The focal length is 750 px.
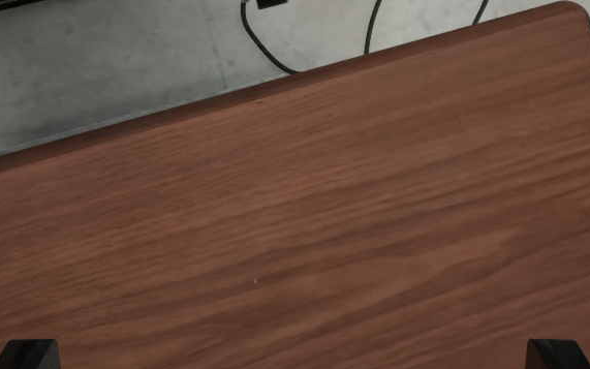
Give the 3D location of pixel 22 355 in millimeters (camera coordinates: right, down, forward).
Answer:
(-42, 26, 116)

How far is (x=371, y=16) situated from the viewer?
47.08 inches

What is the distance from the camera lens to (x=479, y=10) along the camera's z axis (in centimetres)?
122.9

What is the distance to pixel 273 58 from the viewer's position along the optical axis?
3.842 ft

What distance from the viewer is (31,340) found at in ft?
0.394

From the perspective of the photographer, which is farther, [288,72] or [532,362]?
[288,72]

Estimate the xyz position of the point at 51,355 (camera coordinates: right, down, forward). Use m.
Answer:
(-0.039, 0.027, 0.119)

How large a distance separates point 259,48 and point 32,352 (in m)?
1.076

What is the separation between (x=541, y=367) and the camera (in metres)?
0.115

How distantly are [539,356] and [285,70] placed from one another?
42.65 inches

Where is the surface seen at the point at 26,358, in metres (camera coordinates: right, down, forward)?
(-0.041, 0.027, 0.115)

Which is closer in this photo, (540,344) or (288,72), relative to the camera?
(540,344)

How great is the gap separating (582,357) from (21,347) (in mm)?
87

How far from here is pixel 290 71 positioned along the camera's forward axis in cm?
118.0

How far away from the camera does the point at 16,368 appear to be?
113 mm

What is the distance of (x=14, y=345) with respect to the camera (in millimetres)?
119

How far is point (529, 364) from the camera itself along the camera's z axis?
0.398 feet
